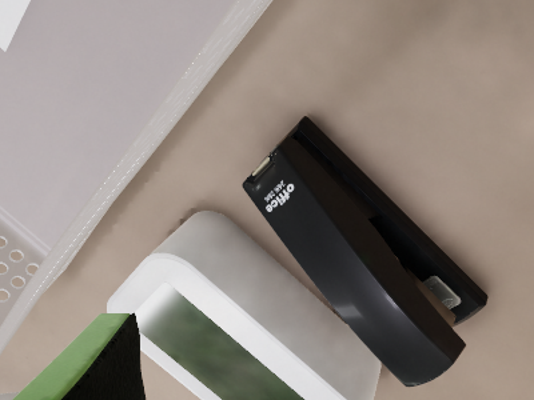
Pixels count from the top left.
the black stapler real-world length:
4.4 inches.
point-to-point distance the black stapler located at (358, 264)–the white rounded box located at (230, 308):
2.8 inches.
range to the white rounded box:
10.6 inches.
